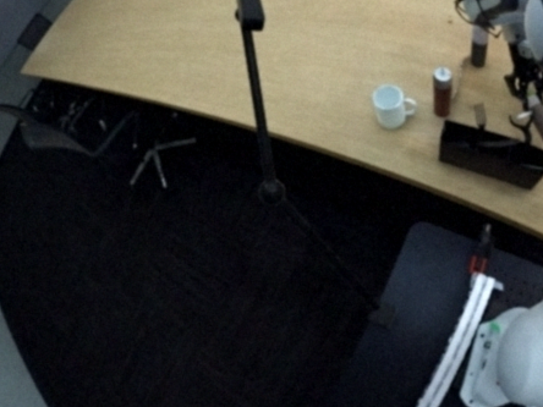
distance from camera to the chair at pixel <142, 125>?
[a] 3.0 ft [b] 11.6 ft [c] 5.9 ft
[c]
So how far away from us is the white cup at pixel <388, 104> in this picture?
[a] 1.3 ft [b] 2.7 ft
[b]
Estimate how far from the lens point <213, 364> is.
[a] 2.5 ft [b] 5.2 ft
[b]
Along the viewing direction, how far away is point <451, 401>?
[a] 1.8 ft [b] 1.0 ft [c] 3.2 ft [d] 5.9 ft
[a]
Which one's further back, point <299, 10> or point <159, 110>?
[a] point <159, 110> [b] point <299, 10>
[a]
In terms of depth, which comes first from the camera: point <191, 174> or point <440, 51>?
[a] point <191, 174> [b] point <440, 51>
[b]
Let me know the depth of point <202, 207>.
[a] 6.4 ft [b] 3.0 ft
[a]
